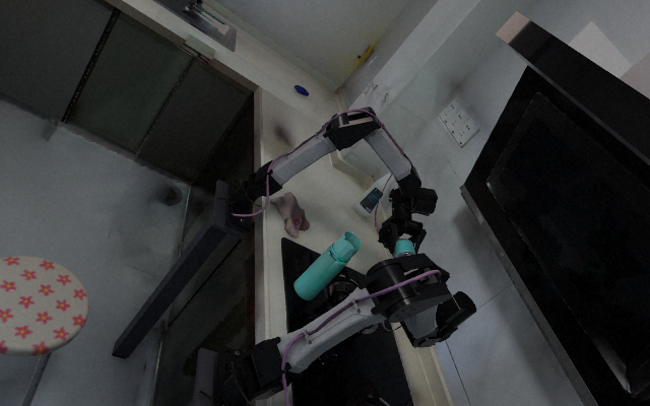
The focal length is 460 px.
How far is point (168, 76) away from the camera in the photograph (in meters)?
2.19

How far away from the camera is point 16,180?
193.0cm

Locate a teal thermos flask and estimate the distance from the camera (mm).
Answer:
(314, 285), 1238 mm

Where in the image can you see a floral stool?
(39,316)

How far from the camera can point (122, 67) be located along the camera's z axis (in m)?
2.13

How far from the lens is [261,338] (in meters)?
1.10

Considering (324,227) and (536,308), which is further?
(324,227)

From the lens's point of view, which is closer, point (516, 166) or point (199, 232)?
point (516, 166)

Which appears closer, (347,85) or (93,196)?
(93,196)

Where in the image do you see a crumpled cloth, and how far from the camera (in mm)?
[290, 212], 1523 mm

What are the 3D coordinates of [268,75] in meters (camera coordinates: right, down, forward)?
(-0.297, -0.671, 2.402)

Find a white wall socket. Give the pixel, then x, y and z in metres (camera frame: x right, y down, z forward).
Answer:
(455, 110), at (0.530, -0.378, 1.855)

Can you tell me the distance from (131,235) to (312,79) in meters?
1.45

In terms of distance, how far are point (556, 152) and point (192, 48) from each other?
1616mm

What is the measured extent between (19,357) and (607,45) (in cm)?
209.0

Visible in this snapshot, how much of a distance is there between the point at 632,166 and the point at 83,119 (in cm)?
229.0

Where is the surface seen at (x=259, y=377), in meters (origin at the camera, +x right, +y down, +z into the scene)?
(-0.117, 0.310, 0.813)

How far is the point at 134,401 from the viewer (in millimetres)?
1597

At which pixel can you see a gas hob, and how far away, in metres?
(338,291), 1.298 metres

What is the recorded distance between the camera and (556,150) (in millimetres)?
1081

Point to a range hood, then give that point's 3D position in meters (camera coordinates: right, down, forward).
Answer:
[582,85], at (0.501, -0.228, 0.888)

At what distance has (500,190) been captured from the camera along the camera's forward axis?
1272 millimetres

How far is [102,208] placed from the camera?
211.6 cm
